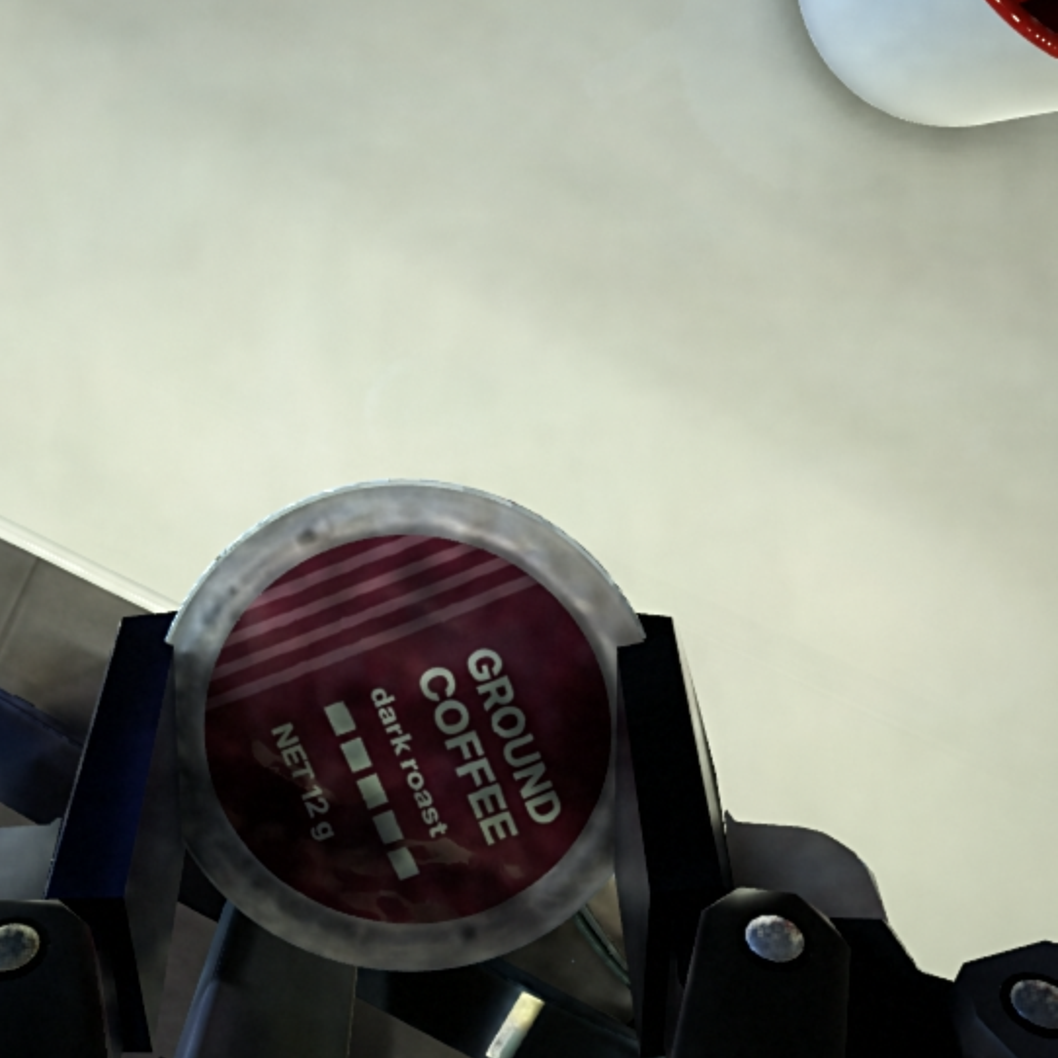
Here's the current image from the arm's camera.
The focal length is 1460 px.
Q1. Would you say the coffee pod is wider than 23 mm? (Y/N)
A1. Y

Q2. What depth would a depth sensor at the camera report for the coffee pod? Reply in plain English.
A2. The coffee pod sits about 146 mm away.

